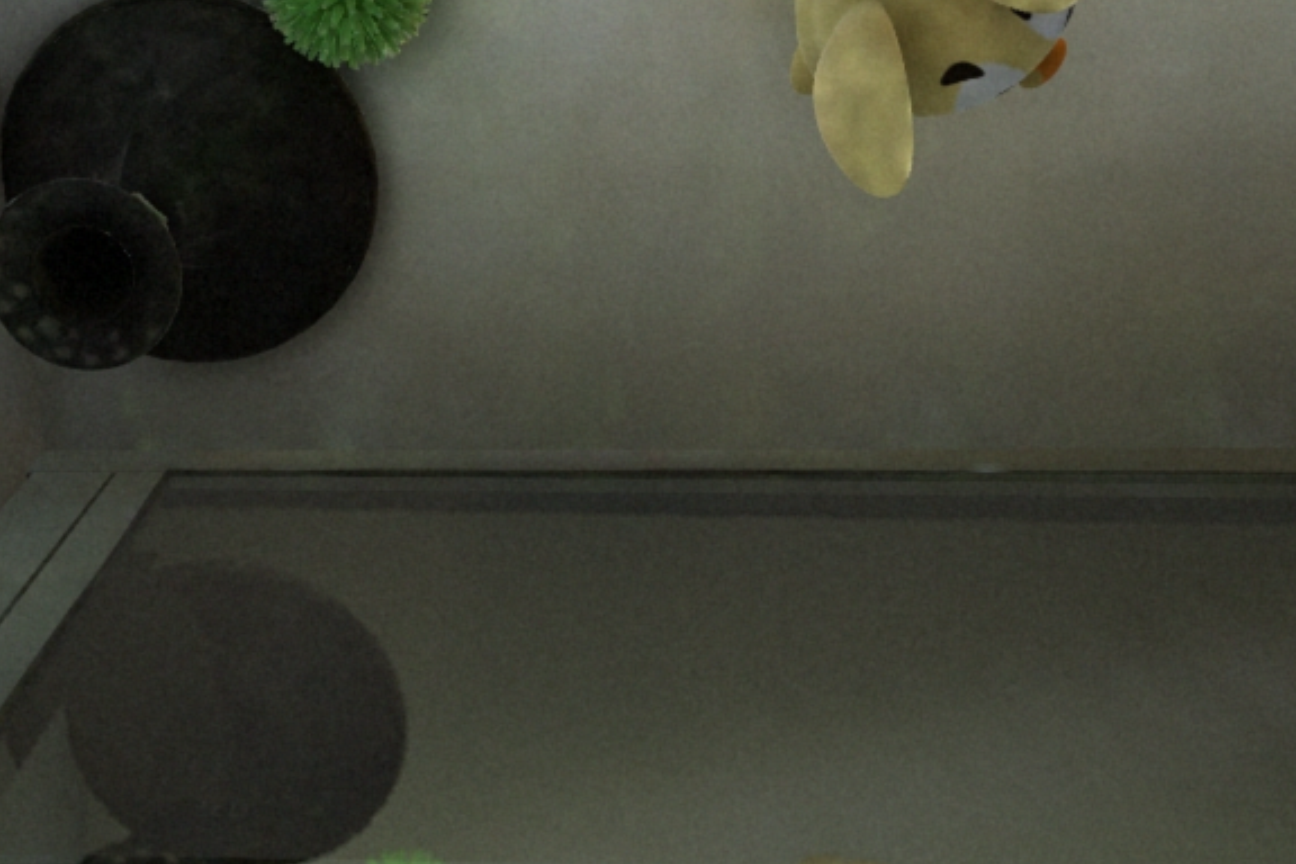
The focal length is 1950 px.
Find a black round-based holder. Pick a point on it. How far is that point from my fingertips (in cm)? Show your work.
Where the fingertips would meet: pixel (619, 806), depth ≈ 13.1 cm
Black round-based holder: pixel (136, 136), depth ≈ 46.0 cm
Forward = object depth − fingertip depth = 46.0 − 13.1 = 32.9 cm
Right of the fingertips ≈ -11.5 cm
Down from the fingertips ≈ -8.3 cm
Total distance = √(forward² + right² + down²) = √(32.9² + (-11.5)² + (-8.3)²) = 35.8 cm
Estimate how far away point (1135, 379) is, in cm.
49.4
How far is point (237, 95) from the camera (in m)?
0.468
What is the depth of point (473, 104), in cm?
47.9
